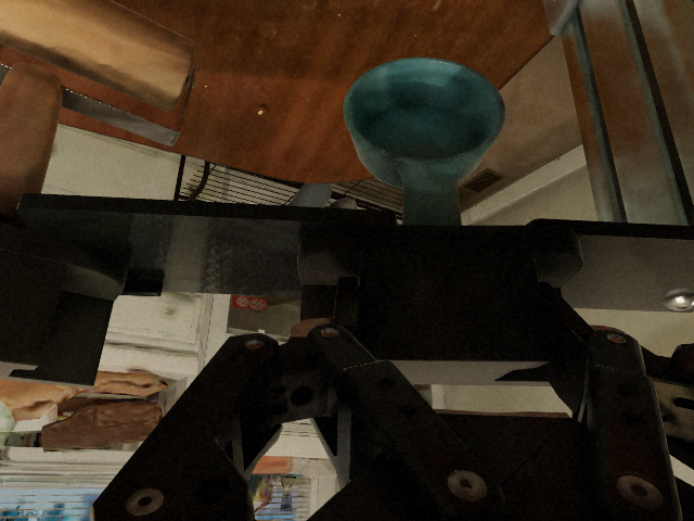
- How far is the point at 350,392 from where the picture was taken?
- about 9.7cm
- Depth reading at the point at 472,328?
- about 14.7cm
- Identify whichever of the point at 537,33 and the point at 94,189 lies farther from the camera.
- the point at 94,189
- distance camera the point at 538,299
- about 15.1cm
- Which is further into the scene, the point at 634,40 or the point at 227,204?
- the point at 634,40
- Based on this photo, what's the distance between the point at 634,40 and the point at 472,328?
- about 19.1cm
